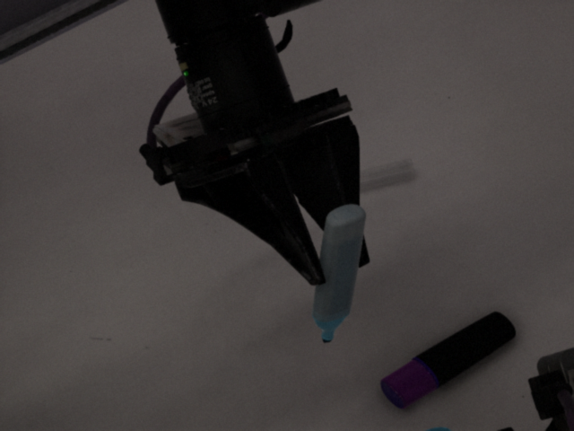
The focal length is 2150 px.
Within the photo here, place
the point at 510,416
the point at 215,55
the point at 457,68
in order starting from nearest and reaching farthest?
the point at 215,55, the point at 510,416, the point at 457,68

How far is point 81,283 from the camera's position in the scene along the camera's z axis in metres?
1.527

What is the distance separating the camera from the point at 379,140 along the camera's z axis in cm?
162.0

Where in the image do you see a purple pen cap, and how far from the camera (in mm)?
(419, 385), 1458 mm

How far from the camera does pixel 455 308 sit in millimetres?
1520

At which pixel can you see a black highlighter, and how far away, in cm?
[482, 336], 148.7 cm

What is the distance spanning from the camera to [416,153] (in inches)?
63.49

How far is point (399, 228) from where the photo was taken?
1.566 metres

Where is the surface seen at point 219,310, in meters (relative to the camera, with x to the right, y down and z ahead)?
(-0.048, 0.067, 1.515)

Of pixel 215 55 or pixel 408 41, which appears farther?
pixel 408 41

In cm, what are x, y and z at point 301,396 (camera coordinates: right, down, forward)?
(1.0, 12.4, 146.9)

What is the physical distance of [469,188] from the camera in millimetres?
1592

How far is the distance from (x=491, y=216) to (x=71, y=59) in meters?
0.351

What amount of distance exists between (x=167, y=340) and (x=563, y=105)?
1.224 ft

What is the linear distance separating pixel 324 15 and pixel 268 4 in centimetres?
42.5

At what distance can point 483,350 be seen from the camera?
1.482m

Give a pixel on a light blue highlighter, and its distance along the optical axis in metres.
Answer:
(343, 271), 1.226 metres

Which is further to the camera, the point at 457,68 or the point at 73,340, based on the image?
the point at 457,68

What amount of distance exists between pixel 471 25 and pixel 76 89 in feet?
1.036

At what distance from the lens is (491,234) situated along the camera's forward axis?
1564 millimetres
